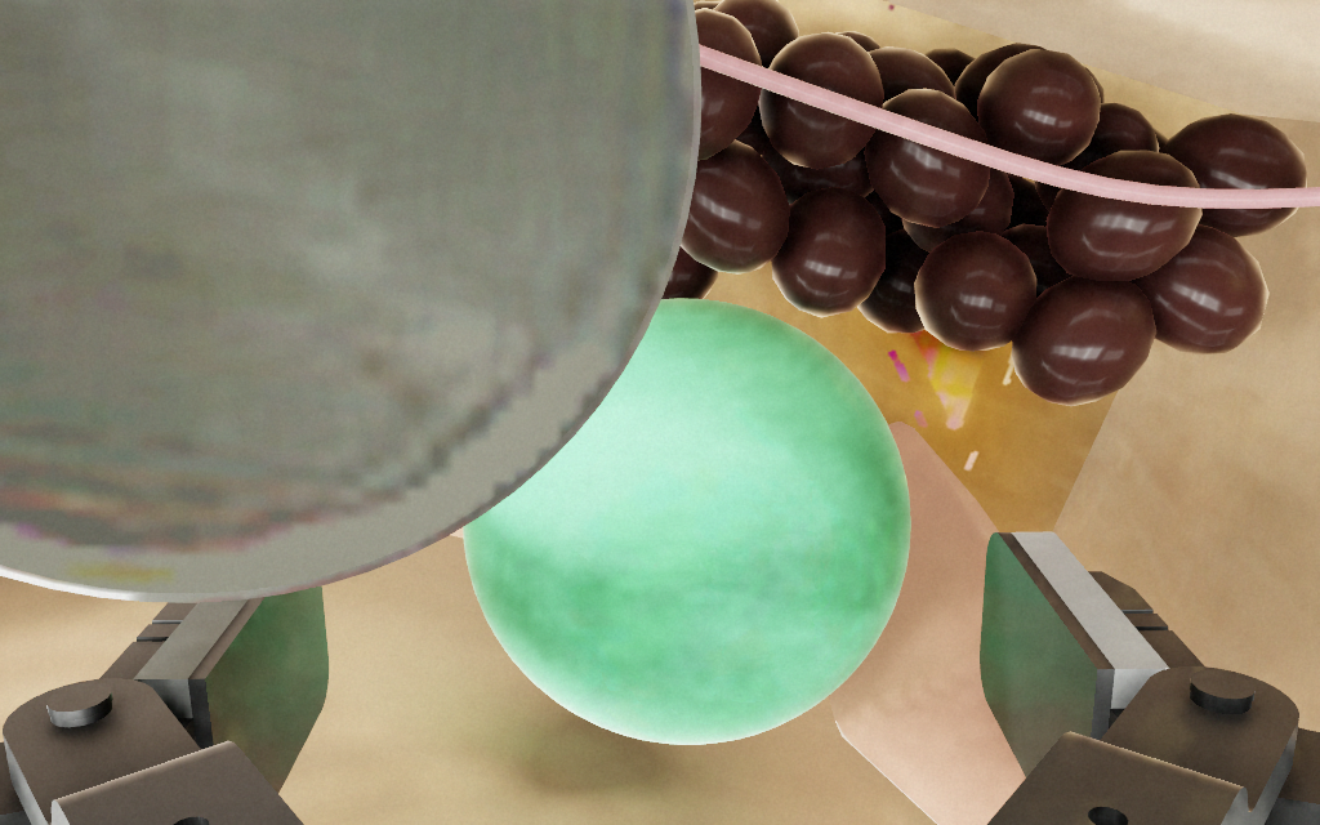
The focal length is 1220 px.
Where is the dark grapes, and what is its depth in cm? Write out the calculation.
Pixel: (1030, 267)
Edges: (943, 342), (1023, 44)
Apparent span = sqrt((1023 - 943)**2 + (342 - 44)**2) = 309 px
True span ~ 4.8 cm
Distance = focal length * true span / apparent span = 1220 * 4.8 / 309 = 19.0 cm
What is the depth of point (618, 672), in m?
0.154
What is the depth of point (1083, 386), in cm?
17.3
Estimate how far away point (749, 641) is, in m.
0.151
